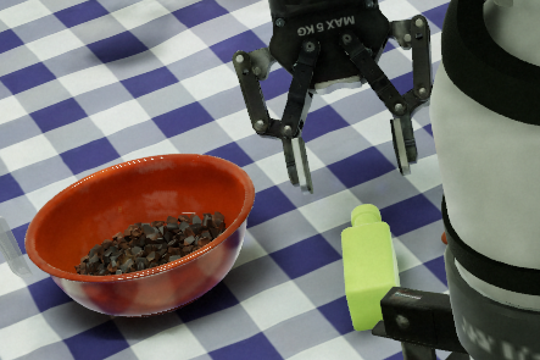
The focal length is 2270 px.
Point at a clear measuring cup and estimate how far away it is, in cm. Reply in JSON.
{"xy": [14, 249], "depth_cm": 157.3}
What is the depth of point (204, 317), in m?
1.553
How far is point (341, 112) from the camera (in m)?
1.763
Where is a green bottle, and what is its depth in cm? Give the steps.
Position in the image: (367, 249)
Edge pixels: (343, 268), (397, 264)
Apparent span = sqrt((397 - 343)**2 + (268 - 264)**2) = 54 px
Real span ~ 3.6 cm
Distance from the camera = focal length * real span / apparent span = 2270 * 3.6 / 54 = 151.3 cm
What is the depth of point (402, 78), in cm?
179.1
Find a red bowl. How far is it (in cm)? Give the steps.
Position in the image: (56, 223)
Edge pixels: (35, 264), (250, 211)
Apparent span = sqrt((250 - 35)**2 + (264 - 211)**2) = 221 px
Real span ~ 15.1 cm
Distance from the camera = focal length * real span / apparent span = 2270 * 15.1 / 221 = 155.1 cm
